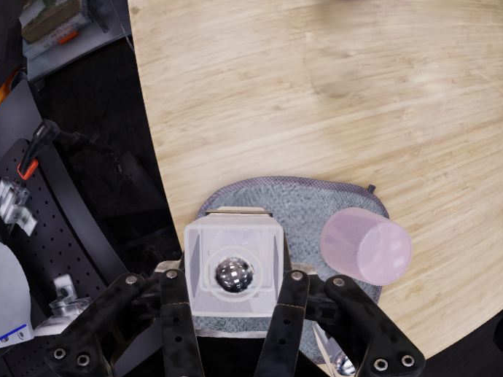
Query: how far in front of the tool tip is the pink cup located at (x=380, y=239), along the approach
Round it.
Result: 0.04 metres
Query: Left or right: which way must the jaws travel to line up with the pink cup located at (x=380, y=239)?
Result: Right
